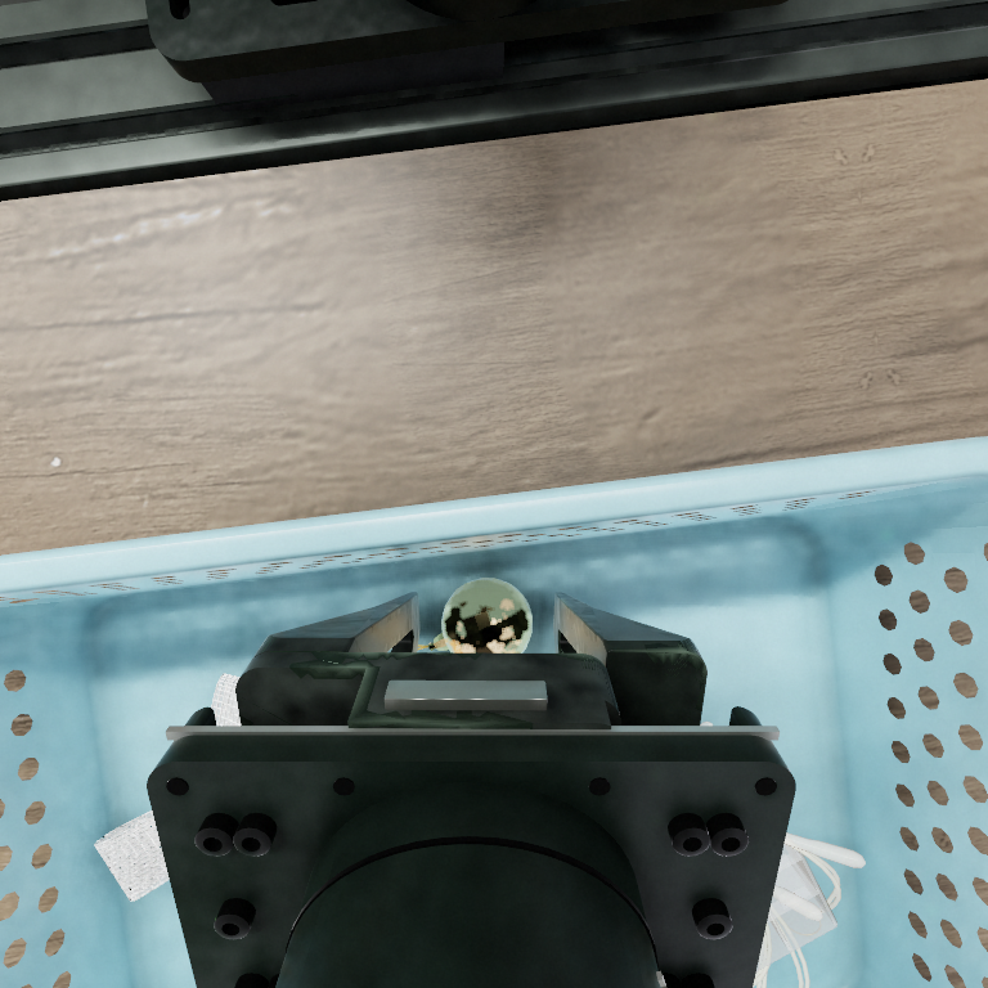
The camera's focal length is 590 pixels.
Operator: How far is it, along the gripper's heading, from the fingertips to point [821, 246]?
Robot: About 5.6 cm.
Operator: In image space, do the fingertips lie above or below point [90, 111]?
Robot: In the picture, the fingertips are below point [90, 111].
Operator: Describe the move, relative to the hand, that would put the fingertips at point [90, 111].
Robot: Roughly 13.7 cm to the left, 15.8 cm up and 6.6 cm forward.
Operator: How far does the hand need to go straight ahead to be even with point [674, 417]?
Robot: Around 3.7 cm to go.
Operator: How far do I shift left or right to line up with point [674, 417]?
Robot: It's 6.7 cm to the right.
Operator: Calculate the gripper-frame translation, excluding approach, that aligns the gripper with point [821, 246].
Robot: Move 11.9 cm to the right and 11.4 cm up.
